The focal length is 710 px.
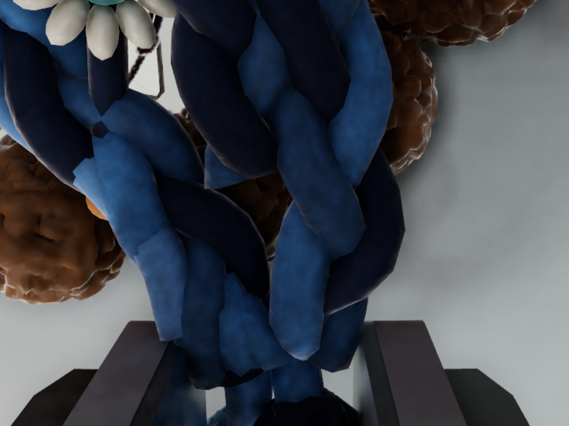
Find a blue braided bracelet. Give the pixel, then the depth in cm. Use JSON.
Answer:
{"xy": [294, 57], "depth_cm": 5.5}

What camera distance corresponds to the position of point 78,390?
0.221ft

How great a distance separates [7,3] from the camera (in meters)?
0.06

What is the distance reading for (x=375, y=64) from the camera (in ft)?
0.19

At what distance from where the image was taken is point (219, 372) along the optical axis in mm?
67

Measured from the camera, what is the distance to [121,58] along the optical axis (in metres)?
0.06

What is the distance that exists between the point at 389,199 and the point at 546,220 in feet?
0.14

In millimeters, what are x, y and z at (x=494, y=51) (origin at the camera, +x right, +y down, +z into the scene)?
(26, -20, 86)

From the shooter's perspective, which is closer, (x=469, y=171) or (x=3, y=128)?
(x=3, y=128)

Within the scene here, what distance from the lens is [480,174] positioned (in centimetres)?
9.3

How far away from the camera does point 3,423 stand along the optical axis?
0.11 meters

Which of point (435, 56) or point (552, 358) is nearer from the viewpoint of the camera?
point (435, 56)

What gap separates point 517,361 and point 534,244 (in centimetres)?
2.0

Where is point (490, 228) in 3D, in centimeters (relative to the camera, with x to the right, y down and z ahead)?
(2.8, 0.2, 9.7)

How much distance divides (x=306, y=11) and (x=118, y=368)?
0.03 metres

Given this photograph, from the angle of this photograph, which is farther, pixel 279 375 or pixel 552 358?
pixel 552 358

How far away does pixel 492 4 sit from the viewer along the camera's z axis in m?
0.07
